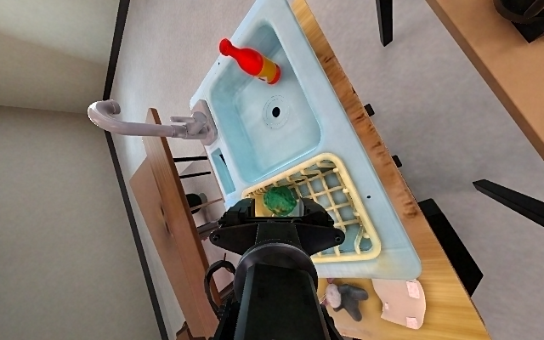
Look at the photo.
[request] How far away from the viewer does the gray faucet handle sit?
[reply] around 0.272 m
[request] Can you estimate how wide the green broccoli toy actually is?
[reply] around 0.047 m
